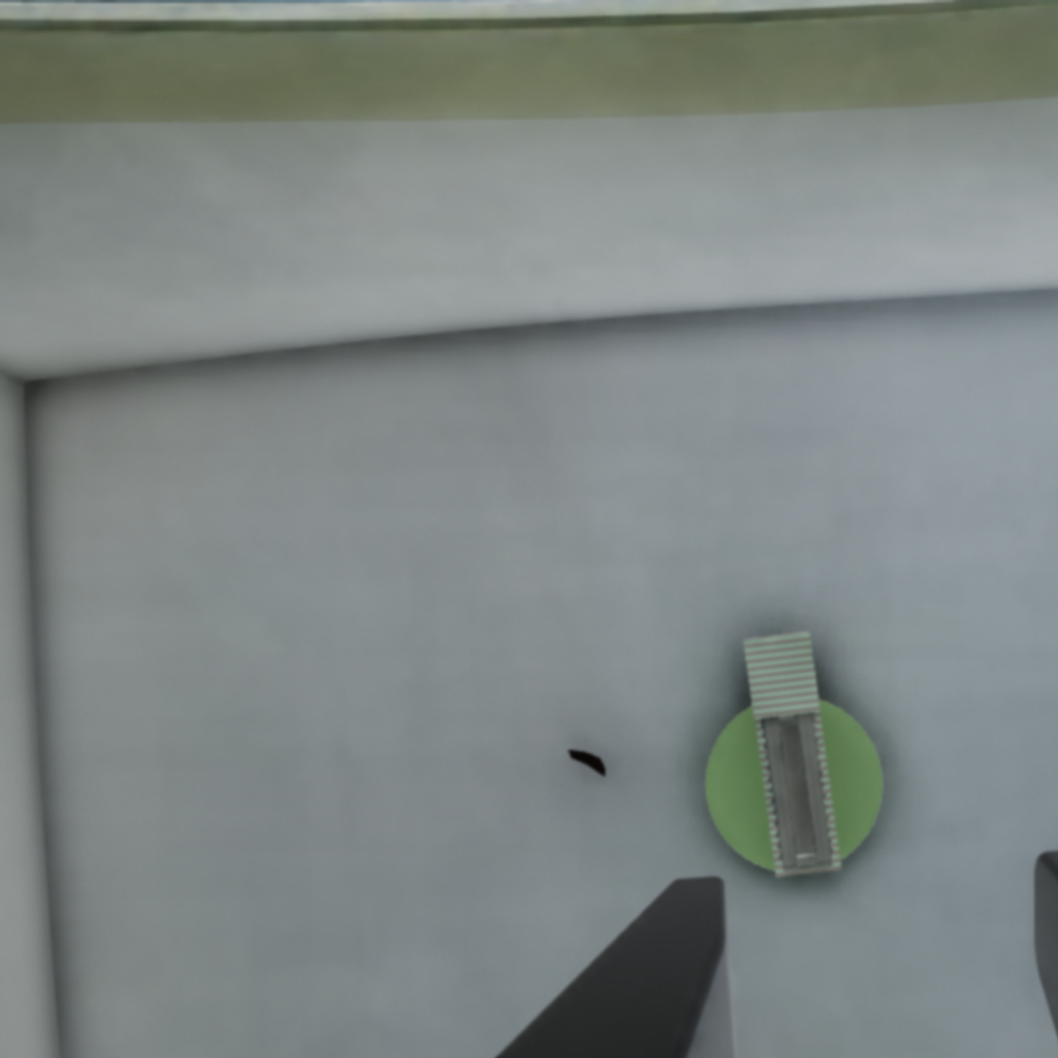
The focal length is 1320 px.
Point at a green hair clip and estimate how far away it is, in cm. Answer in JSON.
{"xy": [783, 775], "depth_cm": 18.5}
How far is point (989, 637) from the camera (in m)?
0.194
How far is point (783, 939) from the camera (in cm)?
19.4
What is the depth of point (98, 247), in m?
0.146
